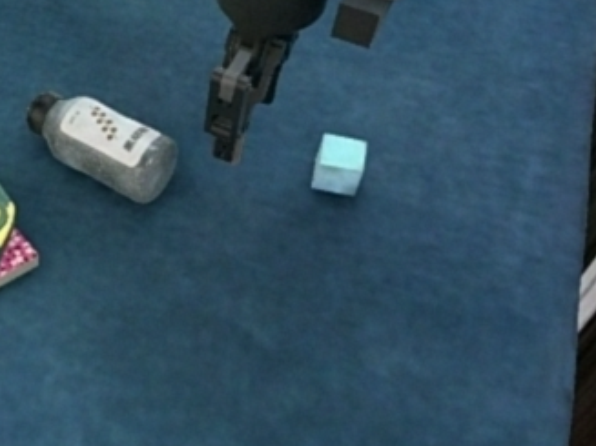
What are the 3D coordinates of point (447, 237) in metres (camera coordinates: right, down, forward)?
(0.117, 0.014, 0.834)

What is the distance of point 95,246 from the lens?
29.83 inches

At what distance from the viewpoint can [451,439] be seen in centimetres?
71.1

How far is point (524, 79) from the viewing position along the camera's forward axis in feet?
3.210

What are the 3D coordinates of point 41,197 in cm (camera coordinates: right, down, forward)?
(-21.4, -2.3, 77.9)

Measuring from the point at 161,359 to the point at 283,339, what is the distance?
0.096 metres

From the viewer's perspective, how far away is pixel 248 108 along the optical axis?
0.688 metres

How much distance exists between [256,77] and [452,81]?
325mm

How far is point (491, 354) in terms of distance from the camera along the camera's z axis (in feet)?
2.514

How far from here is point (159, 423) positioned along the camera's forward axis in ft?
2.195

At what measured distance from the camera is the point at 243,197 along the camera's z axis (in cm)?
82.1

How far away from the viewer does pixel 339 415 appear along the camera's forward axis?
0.704 meters
